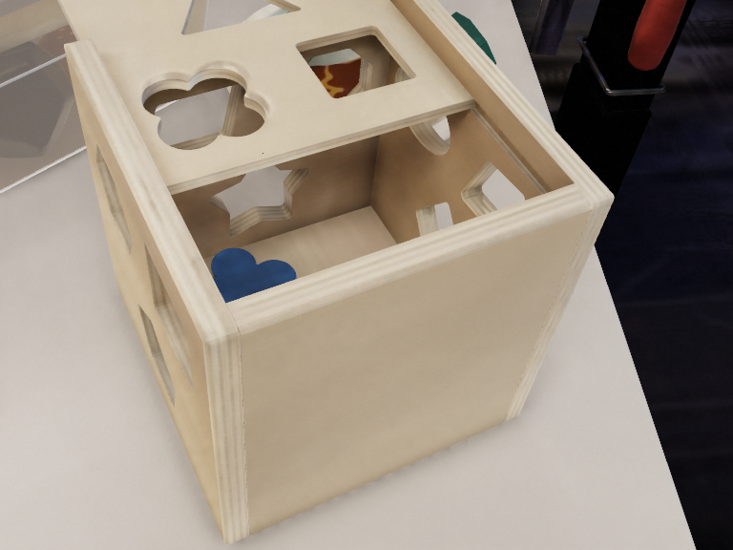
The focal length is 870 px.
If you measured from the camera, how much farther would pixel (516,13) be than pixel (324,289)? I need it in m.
1.647 m
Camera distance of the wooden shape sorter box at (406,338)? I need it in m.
0.282 m
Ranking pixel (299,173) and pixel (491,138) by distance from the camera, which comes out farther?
pixel (299,173)
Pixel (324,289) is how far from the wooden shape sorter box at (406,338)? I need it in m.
0.048 m
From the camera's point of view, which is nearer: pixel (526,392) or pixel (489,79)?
pixel (489,79)
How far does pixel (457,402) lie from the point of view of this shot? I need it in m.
0.342 m
